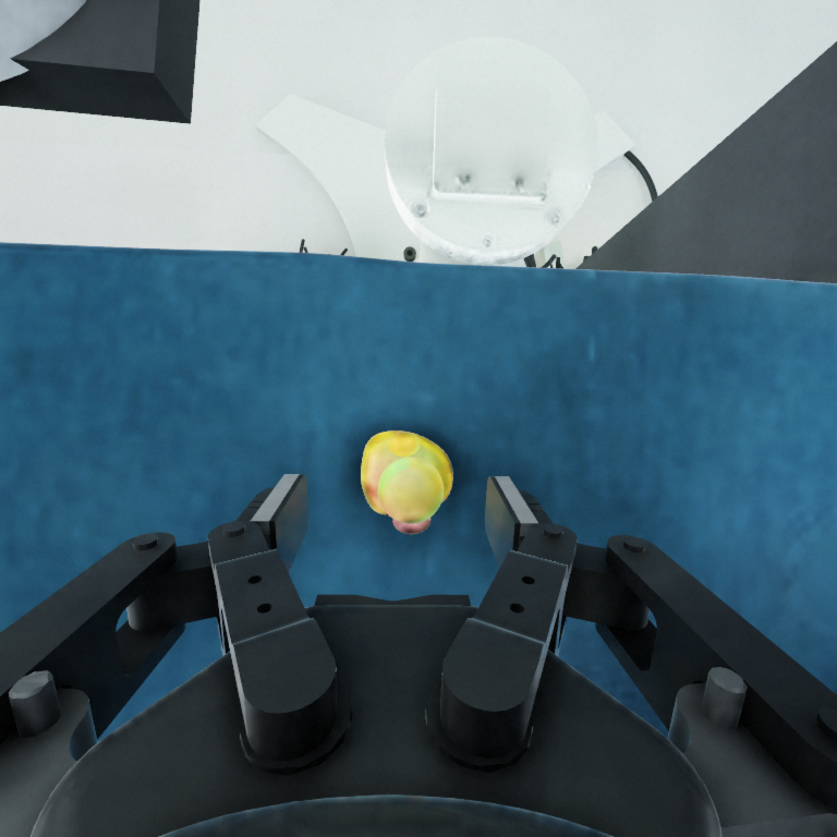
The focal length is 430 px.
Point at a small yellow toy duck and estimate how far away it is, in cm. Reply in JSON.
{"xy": [409, 497], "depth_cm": 14.6}
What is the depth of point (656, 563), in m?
0.099
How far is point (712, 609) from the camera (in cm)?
8.4
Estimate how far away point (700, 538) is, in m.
0.190
